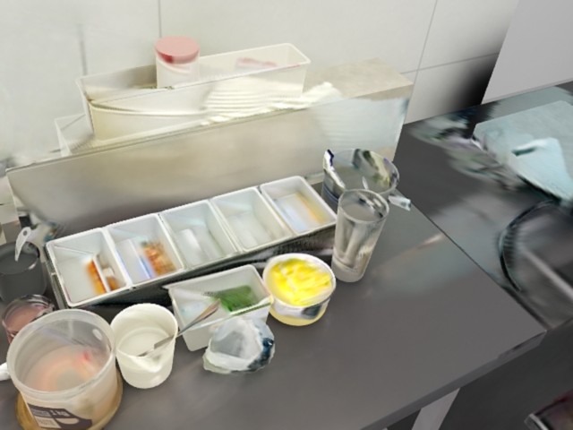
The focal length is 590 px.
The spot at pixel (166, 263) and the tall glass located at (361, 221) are 31.3cm apart.
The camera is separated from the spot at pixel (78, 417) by 73.8cm.
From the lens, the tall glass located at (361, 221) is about 90.2cm away.
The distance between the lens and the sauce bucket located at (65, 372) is 78.9cm.
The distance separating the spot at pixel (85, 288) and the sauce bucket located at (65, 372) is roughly 14.3cm.
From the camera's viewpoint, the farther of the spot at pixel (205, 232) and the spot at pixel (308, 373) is the spot at pixel (205, 232).
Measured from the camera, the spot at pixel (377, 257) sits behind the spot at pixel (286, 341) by 15.8cm.
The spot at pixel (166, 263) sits 93.3cm from the camera.
